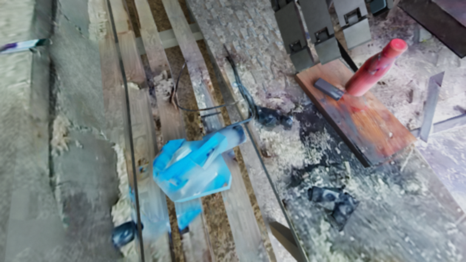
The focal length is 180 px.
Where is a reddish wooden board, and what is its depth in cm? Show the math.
Pixel: (386, 134)
Edge pixels: (318, 63), (391, 154)
Size in the image = sqrt((391 - 318)**2 + (154 - 63)**2) = 117 px
Real size ~ 32.9 cm
Distance from the camera = focal length * real size / size in the image = 180 * 32.9 / 117 = 50.6 cm
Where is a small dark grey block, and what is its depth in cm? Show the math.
Pixel: (330, 92)
Edge pixels: (316, 81), (341, 96)
Size in the image = sqrt((341 - 316)**2 + (96 - 81)**2) = 29 px
Real size ~ 8.3 cm
Distance from the camera = focal length * real size / size in the image = 180 * 8.3 / 29 = 51.5 cm
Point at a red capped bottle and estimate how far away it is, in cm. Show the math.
Pixel: (357, 84)
Edge pixels: (349, 94), (387, 56)
Size in the image = sqrt((387 - 349)**2 + (94 - 56)**2) = 54 px
Real size ~ 13.1 cm
Distance from the camera = focal length * real size / size in the image = 180 * 13.1 / 54 = 43.7 cm
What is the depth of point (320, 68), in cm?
56.9
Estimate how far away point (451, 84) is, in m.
1.388
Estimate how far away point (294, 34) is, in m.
0.240
